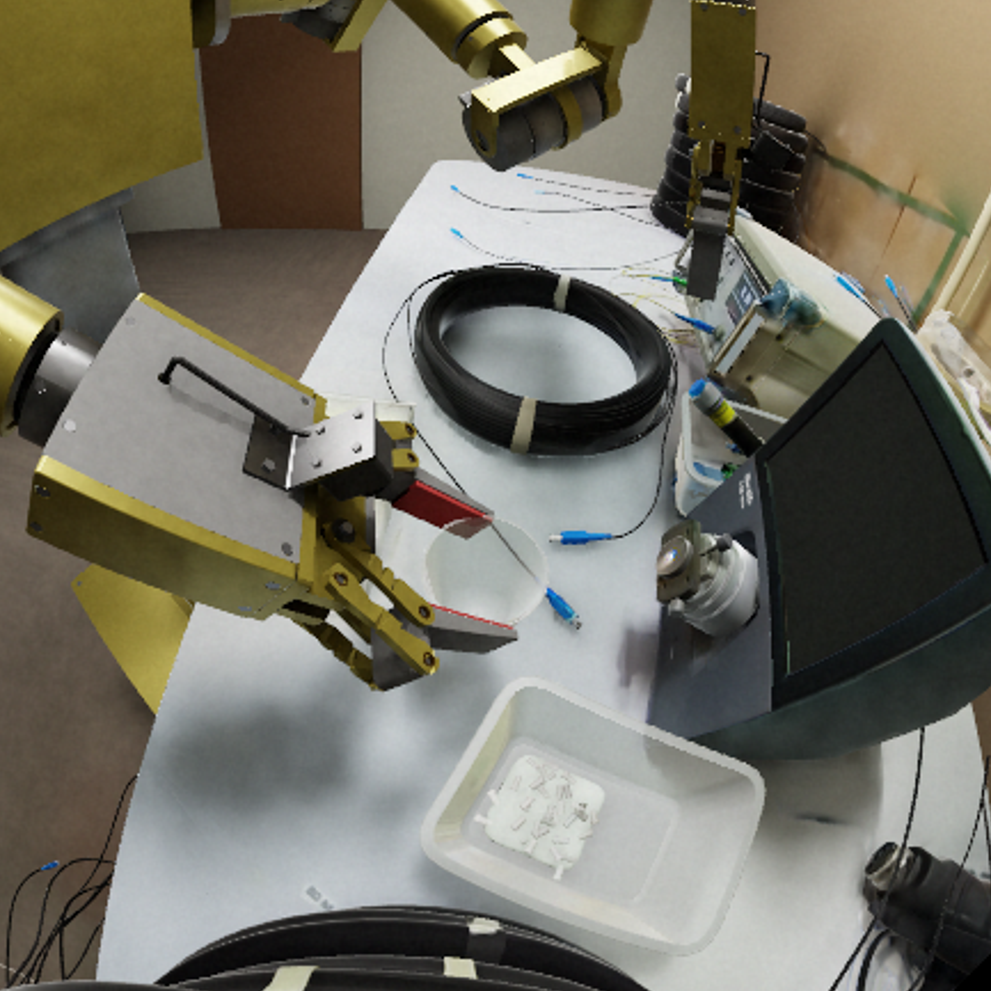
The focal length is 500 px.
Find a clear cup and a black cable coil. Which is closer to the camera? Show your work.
Clear cup: at (513, 568), depth: about 28.5 cm
Black cable coil: at (513, 424), depth: about 46.0 cm
Compare the depths: 28.5 < 46.0
Closer: clear cup
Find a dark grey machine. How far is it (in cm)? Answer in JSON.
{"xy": [777, 641], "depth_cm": 22.8}
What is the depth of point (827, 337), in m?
0.392
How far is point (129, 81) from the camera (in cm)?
26.1
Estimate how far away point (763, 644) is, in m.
0.238
